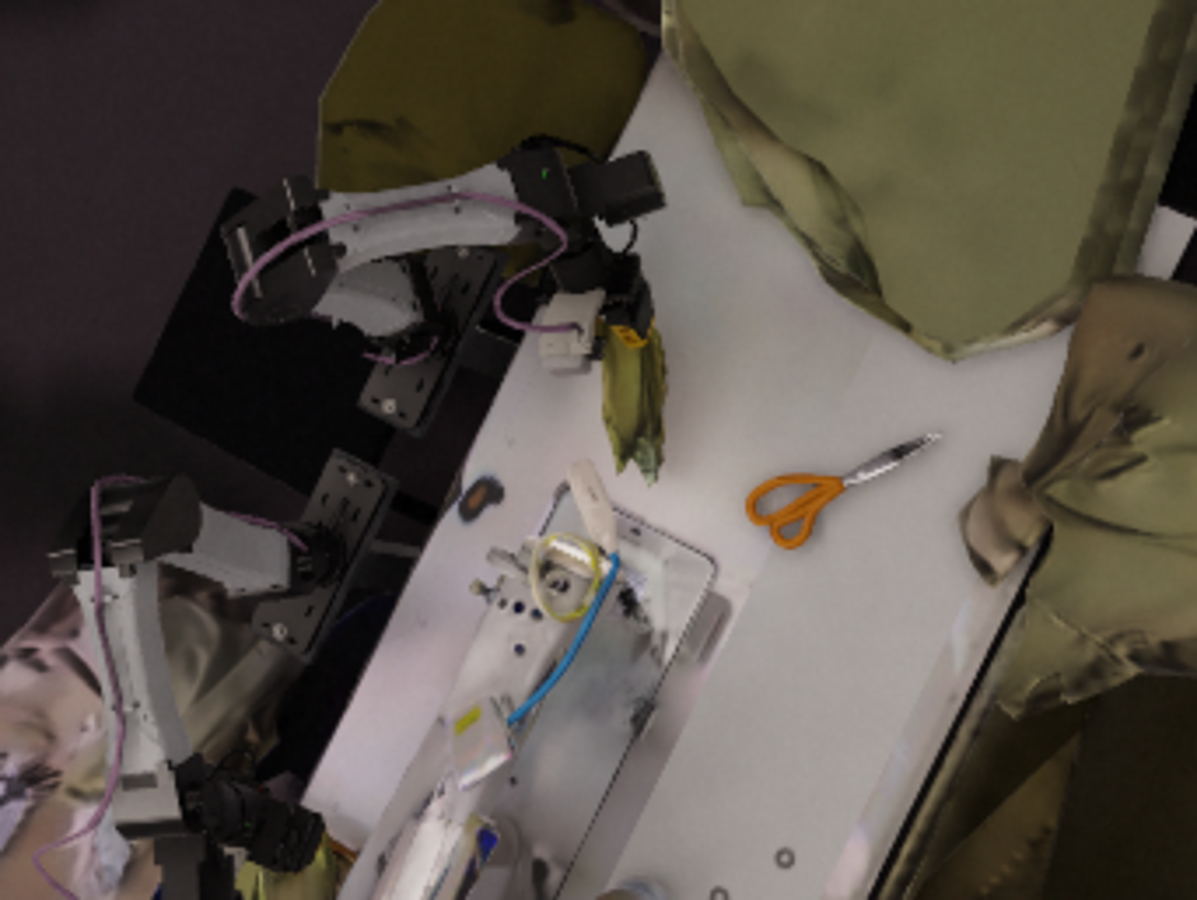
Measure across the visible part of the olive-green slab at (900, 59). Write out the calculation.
Actual size: about 40.8 cm
Endpoints: (714, 59), (1136, 59)
Size in pixels = 1136 - 714 = 422 px
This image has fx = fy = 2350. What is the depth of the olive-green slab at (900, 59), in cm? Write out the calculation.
Depth = focal length * actual size / size in pixels = 2350 * 40.8 / 422 = 227.2 cm
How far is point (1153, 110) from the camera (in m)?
2.20
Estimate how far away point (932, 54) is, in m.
2.27
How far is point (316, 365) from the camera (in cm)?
285.3
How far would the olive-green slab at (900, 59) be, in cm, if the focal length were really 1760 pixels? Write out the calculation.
Depth = focal length * actual size / size in pixels = 1760 * 40.8 / 422 = 170.2 cm
